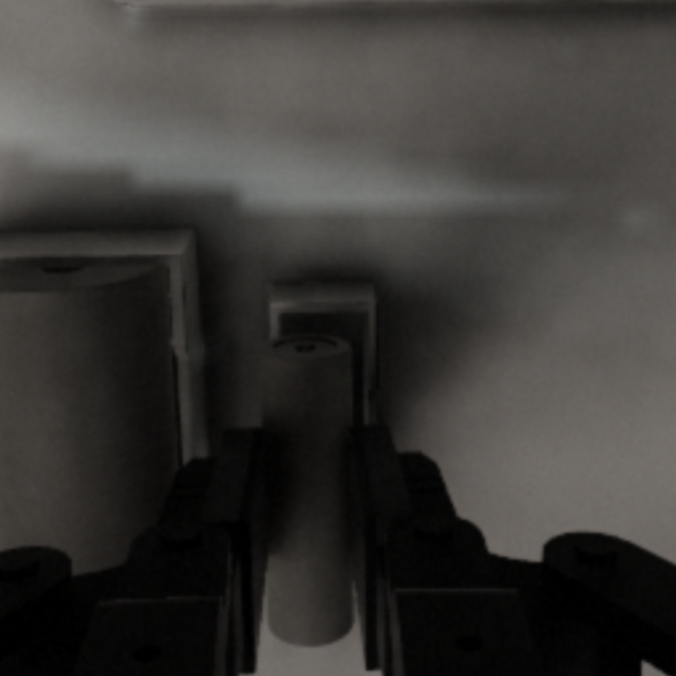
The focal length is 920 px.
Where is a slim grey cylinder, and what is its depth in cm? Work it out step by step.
Pixel: (314, 462)
Opposite edges: (305, 334), (309, 646)
Size in the image = sqrt((309 - 305)**2 + (646 - 334)**2) = 312 px
Physical size ~ 5.2 cm
Depth = focal length * physical size / size in the image = 920 * 5.2 / 312 = 15.3 cm
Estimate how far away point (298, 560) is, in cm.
15.1
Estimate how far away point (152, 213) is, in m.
0.17
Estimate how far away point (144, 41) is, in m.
0.16
